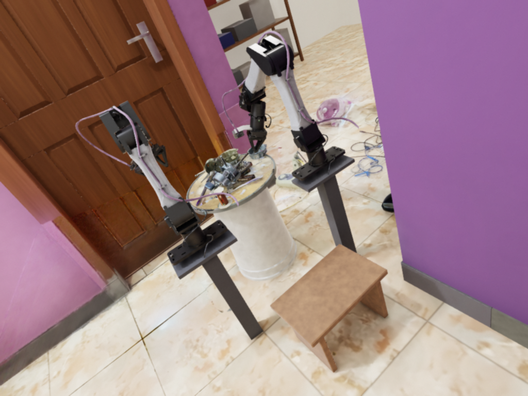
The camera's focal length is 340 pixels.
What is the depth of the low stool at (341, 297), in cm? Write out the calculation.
Actual span ≈ 37.5 cm
Opposite edges: (300, 340), (375, 263)
Span in pixels = √((375 - 300)² + (340 - 263)²) = 107 px
Depth = focal length × actual span / span in pixels = 340 × 37.5 / 107 = 119.2 cm
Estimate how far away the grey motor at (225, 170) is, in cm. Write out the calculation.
Actual span ≈ 9.1 cm
Opposite edges: (218, 166), (239, 177)
Span in pixels = √((239 - 218)² + (177 - 166)²) = 24 px
Depth = focal length × actual span / span in pixels = 340 × 9.1 / 24 = 128.9 cm
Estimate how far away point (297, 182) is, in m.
1.198
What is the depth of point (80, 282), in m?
1.645
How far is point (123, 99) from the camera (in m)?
1.616
